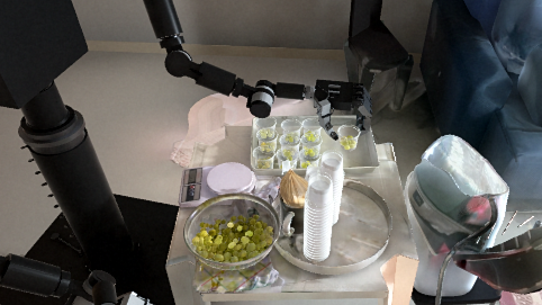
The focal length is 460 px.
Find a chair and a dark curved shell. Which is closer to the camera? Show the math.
Chair: pixel (475, 295), depth ≈ 157.9 cm
Dark curved shell: pixel (531, 252), depth ≈ 122.5 cm
Compare the depths: 122.5 < 157.9
Closer: dark curved shell
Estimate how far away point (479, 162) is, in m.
1.480
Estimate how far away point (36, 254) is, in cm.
166.6
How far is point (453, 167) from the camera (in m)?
1.593
